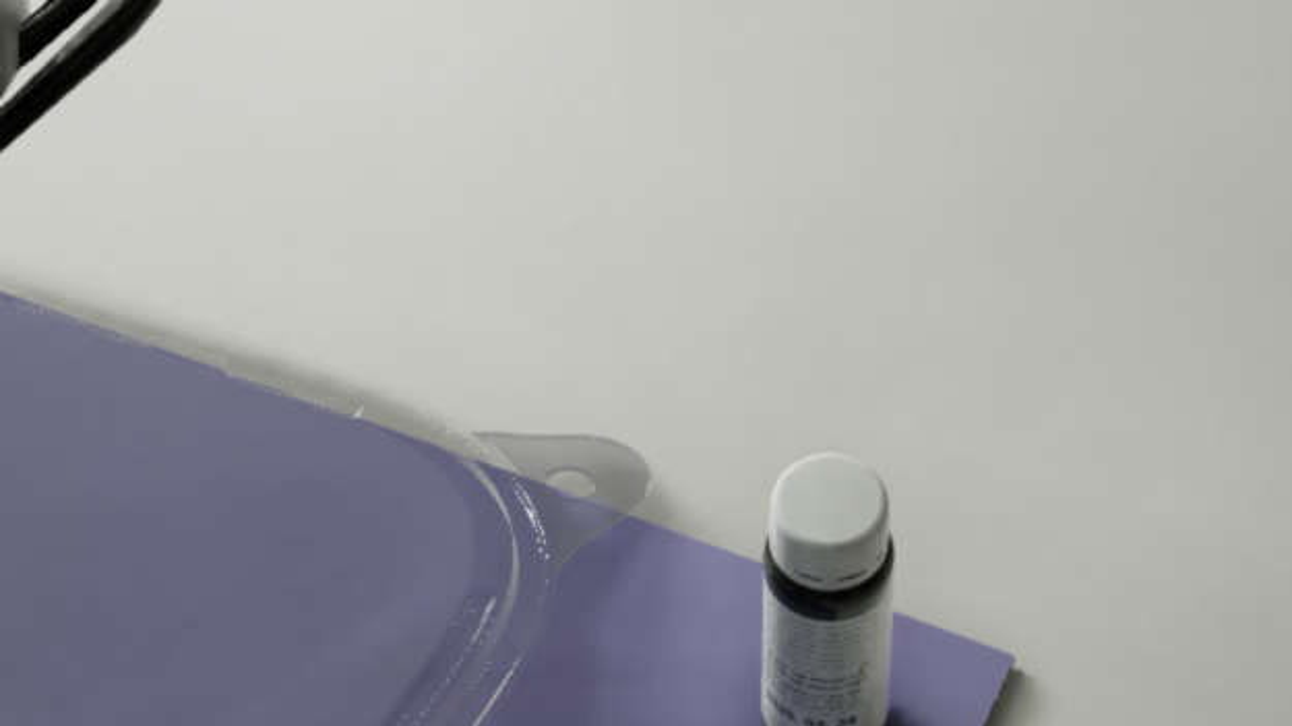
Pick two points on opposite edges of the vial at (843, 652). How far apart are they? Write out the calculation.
Real size ≈ 2.3 cm
Endpoints: (762, 651), (890, 653)
Apparent size = √((890 − 762)² + (653 − 651)²) = 128 px
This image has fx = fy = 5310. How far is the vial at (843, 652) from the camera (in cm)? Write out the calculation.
Depth = focal length × real size / apparent size = 5310 × 2.3 / 128 = 95.4 cm
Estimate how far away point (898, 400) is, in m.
1.052
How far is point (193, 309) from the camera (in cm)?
106.3
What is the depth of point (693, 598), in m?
1.022
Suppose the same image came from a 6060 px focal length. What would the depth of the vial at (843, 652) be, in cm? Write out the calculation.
Depth = focal length × real size / apparent size = 6060 × 2.3 / 128 = 108.9 cm
